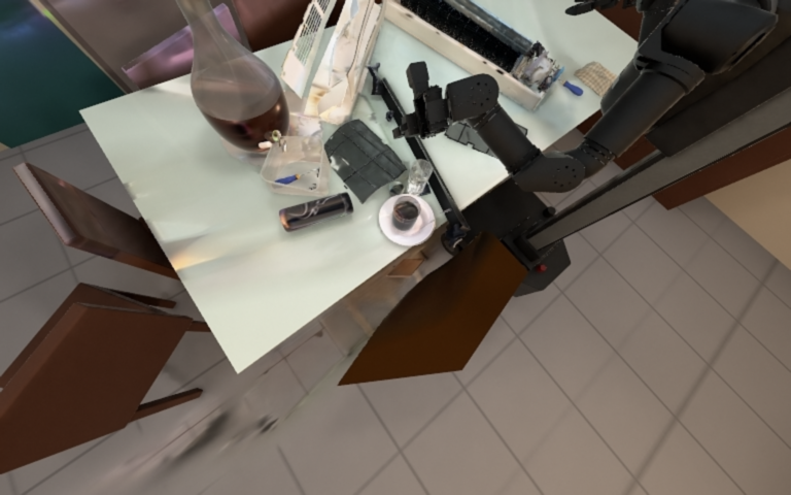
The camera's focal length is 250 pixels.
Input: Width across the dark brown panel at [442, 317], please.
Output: 35.2 cm
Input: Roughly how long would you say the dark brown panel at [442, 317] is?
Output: 74.3 cm
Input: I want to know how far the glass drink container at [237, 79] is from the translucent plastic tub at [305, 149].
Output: 24.5 cm
